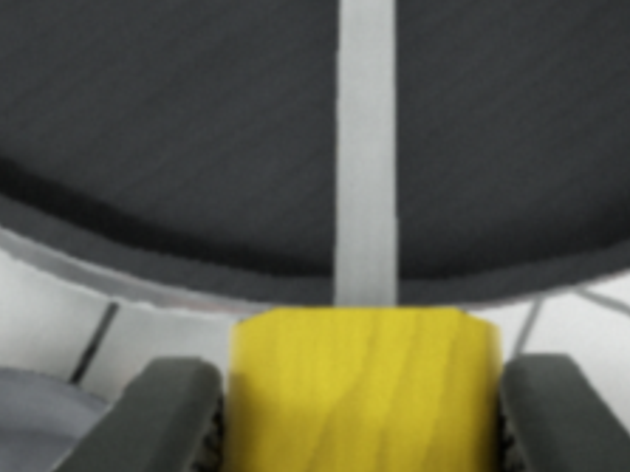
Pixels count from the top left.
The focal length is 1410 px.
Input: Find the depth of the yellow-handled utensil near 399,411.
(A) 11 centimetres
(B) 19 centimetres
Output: A
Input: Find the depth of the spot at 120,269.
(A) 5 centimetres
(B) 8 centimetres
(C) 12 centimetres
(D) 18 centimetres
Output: D
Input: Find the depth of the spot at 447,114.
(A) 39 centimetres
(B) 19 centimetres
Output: B
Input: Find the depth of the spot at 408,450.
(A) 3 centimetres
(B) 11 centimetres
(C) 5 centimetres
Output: B
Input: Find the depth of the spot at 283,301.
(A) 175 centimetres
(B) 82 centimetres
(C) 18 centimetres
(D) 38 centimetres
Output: C
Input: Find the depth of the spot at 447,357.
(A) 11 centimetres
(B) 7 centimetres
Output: A
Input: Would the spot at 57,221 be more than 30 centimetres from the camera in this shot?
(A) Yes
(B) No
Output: B
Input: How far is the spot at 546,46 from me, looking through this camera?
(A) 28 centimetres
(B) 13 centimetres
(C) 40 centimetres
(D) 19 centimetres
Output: D
